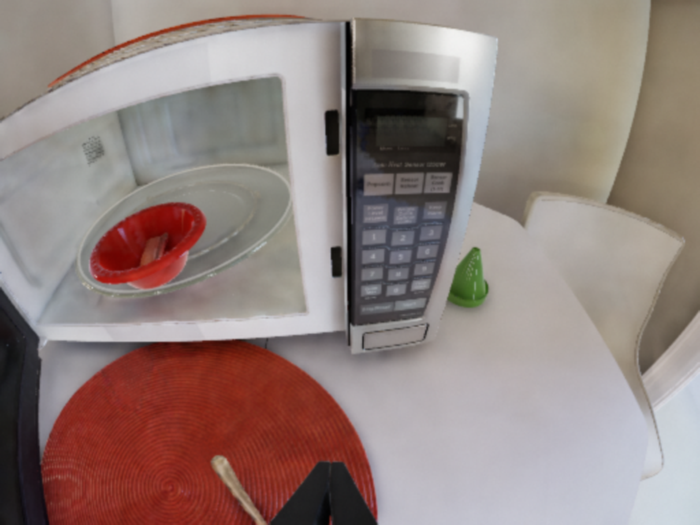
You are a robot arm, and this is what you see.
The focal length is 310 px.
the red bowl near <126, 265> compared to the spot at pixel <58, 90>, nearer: spot at pixel <58, 90>
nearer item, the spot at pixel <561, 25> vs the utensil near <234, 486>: utensil near <234, 486>
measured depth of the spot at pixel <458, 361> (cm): 31.3
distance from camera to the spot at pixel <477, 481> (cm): 20.7
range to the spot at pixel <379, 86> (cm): 14.5
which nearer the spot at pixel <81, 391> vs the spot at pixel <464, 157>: spot at pixel <464, 157>
